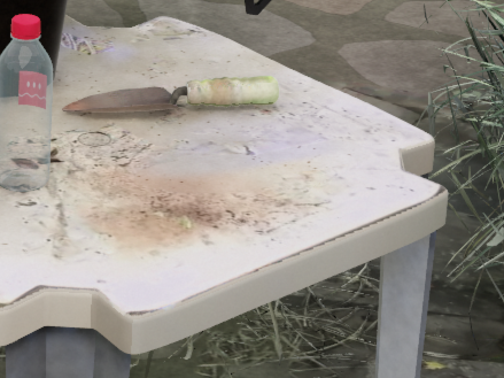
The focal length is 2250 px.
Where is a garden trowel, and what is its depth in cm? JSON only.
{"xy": [232, 87], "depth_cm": 270.4}
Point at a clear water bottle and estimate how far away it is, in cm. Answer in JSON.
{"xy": [23, 116], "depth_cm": 244.9}
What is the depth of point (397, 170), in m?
2.572
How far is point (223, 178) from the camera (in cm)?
253.7
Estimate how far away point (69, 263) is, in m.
2.335
